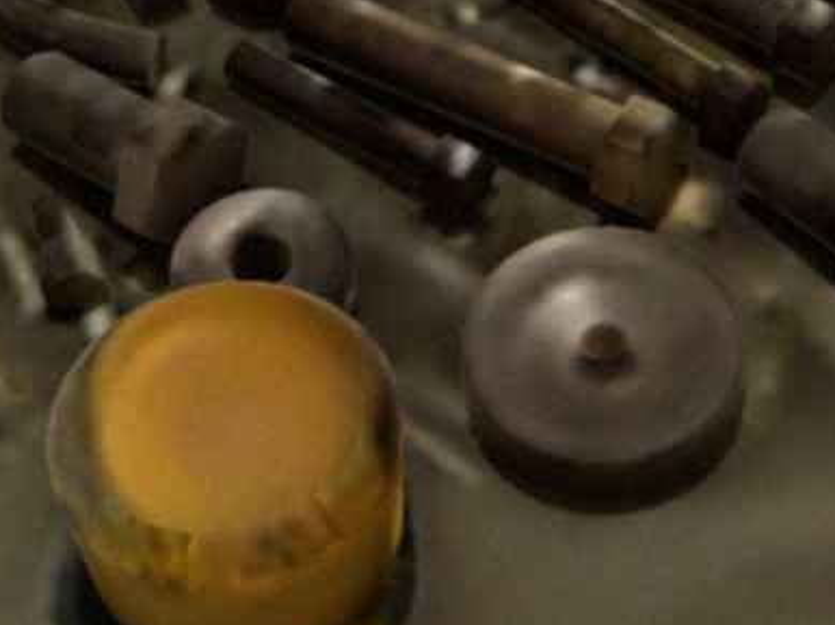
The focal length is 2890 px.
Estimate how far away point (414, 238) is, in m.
0.299
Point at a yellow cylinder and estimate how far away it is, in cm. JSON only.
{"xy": [232, 502], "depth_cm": 25.4}
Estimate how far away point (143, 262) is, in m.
0.295
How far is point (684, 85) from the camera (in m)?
0.308
